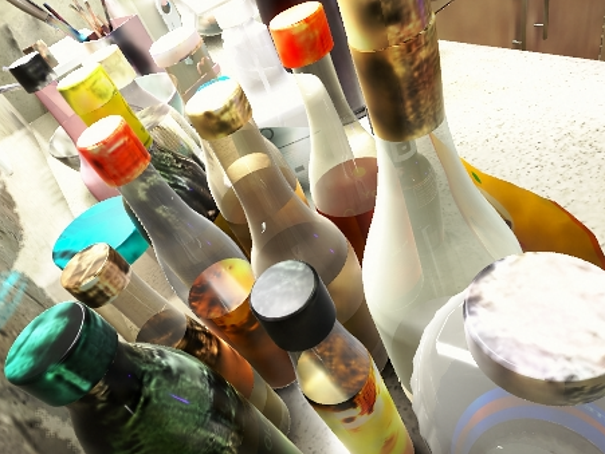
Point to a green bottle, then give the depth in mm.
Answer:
(158, 397), 166 mm

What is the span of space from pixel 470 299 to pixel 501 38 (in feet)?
4.208

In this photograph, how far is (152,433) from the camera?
16.3cm

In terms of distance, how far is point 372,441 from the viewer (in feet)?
0.747

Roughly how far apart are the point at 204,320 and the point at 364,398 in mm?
133

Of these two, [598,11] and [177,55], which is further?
[598,11]

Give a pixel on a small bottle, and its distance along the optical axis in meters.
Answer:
(330, 359), 0.179 meters

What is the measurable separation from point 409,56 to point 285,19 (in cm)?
11.5

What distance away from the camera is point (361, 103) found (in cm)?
59.2

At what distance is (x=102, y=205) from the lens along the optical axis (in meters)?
0.389

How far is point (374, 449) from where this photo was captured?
0.236m

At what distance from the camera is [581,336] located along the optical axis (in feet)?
0.347

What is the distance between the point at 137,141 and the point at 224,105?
0.061 meters

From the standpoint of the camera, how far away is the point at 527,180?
42.6 centimetres

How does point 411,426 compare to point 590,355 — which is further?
point 411,426

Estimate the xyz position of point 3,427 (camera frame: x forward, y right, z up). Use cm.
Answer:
(16.7, -11.9, -8.0)

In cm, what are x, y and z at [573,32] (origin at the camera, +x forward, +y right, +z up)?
(137.5, 84.6, 60.7)

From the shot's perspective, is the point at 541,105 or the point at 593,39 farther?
the point at 593,39

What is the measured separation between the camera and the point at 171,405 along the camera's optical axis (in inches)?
6.63
